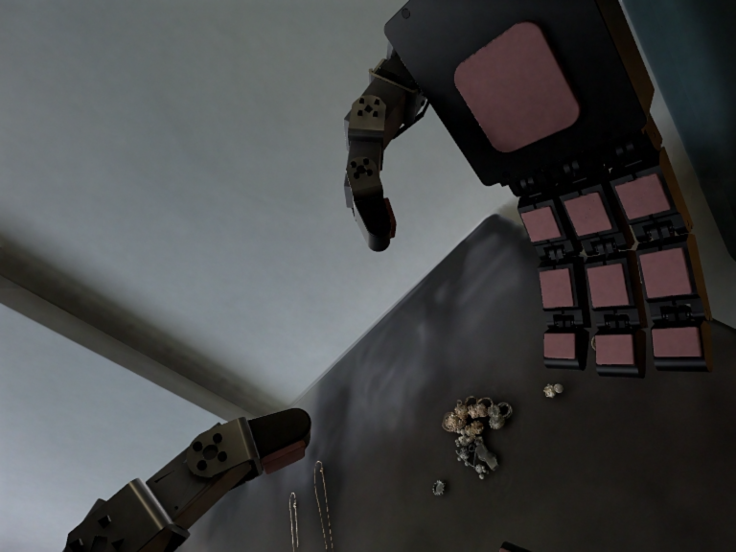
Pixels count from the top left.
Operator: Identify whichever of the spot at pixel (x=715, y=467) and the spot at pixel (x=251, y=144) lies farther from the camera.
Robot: The spot at pixel (x=251, y=144).
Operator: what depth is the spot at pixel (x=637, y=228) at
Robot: Approximately 0.266 m.
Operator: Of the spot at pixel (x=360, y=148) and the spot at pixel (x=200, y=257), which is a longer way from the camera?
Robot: The spot at pixel (x=200, y=257).
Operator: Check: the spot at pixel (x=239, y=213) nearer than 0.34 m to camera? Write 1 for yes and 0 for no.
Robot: 0
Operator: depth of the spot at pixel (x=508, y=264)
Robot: Approximately 0.532 m.
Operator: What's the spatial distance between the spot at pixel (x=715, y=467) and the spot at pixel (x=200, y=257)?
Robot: Approximately 0.619 m.
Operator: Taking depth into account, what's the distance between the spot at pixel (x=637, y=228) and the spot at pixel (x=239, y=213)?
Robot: Approximately 0.497 m.
